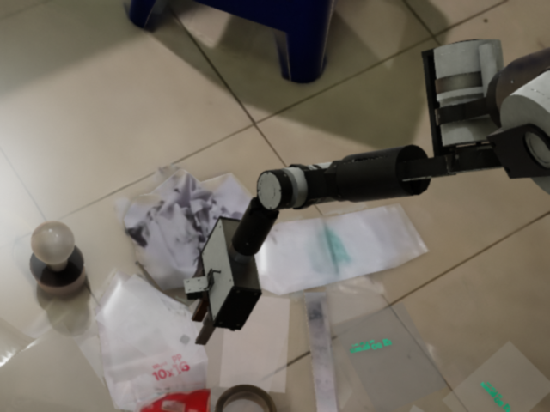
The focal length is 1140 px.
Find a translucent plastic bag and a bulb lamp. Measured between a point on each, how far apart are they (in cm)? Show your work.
Translucent plastic bag: pixel (168, 339), depth ≈ 183.0 cm
Bulb lamp: pixel (66, 275), depth ≈ 182.0 cm
Offset across the image ≈ 19.2 cm
Depth offset = 183.0 - 182.0 = 1.0 cm
Straight-line distance = √(offset across the image² + depth offset²) = √(19.2² + 1.0²) = 19.2 cm
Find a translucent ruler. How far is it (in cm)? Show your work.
Position in the image: (322, 375)
Edge pixels: (310, 353), (332, 351)
Size in the image = √((332 - 310)² + (353 - 351)²) = 22 px
Physical size ≈ 3.7 cm
Distance = focal length × physical size / size in the image = 1140 × 3.7 / 22 = 191.7 cm
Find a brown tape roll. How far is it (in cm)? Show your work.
Position in the image: (257, 396)
Edge pixels: (219, 398), (271, 398)
Size in the image = 271 - 219 = 52 px
Physical size ≈ 8.1 cm
Distance = focal length × physical size / size in the image = 1140 × 8.1 / 52 = 177.6 cm
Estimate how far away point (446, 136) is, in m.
1.295
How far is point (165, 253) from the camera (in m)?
1.852
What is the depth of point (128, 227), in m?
1.918
